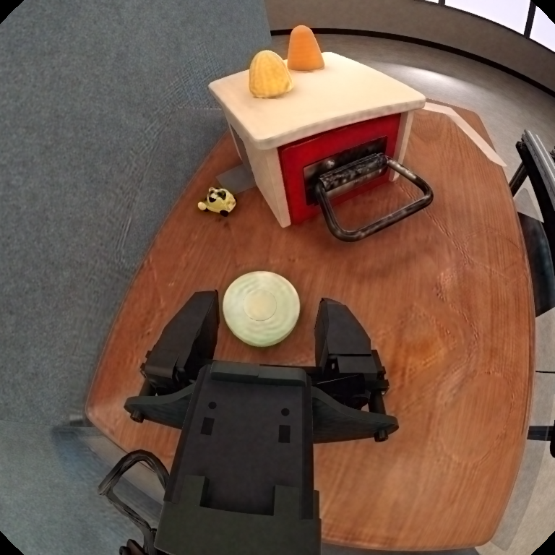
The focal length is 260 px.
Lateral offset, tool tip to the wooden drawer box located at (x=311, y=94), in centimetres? 3.1 centimetres to the right
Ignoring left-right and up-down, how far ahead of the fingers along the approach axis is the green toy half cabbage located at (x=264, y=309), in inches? approximately 1.0 inches
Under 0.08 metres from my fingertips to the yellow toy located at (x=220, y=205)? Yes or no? no
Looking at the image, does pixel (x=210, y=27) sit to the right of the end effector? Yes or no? no
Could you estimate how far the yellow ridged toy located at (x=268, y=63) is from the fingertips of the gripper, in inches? approximately 6.7 inches
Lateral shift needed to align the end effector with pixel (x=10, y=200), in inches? 7.1 inches to the left
